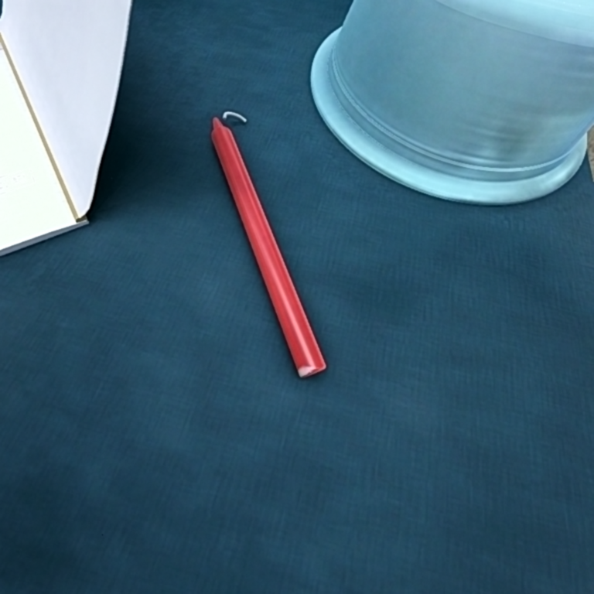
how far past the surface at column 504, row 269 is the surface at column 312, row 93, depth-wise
I'd say 2.0 in.
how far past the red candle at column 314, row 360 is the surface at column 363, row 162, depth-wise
I'd say 2.9 in.
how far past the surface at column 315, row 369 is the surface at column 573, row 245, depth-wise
I'd say 2.4 in.
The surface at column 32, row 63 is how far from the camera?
Roughly 7.3 in.
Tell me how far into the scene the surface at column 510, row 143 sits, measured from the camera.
Close to 7.0 in.
